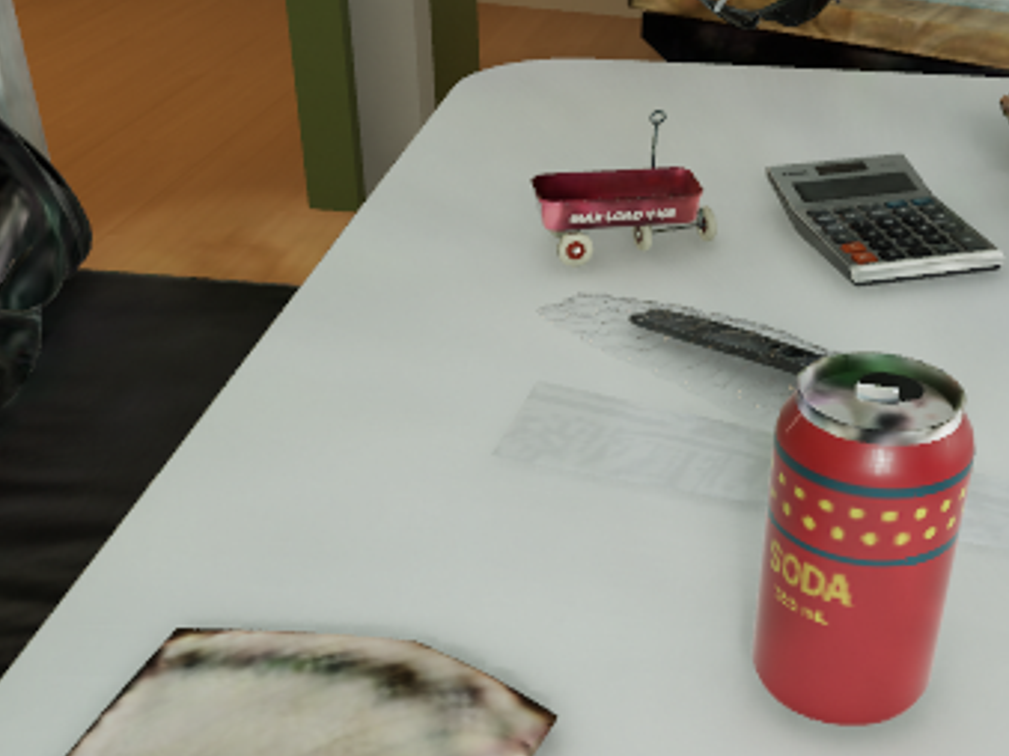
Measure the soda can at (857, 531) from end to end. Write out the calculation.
True span ≈ 13.0 cm
Opposite edges: (822, 722), (891, 354)
Span in the image = √((891 - 822)² + (722 - 354)²) = 374 px
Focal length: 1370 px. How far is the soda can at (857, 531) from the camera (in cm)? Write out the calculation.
Distance from the camera = focal length · true span / span in the image = 1370 · 13.0 / 374 = 47.6 cm
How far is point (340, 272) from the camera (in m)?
0.82
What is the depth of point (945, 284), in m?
0.81
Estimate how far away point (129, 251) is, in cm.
268.0
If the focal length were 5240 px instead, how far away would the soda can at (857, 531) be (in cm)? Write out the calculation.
Distance from the camera = focal length · true span / span in the image = 5240 · 13.0 / 374 = 182.1 cm
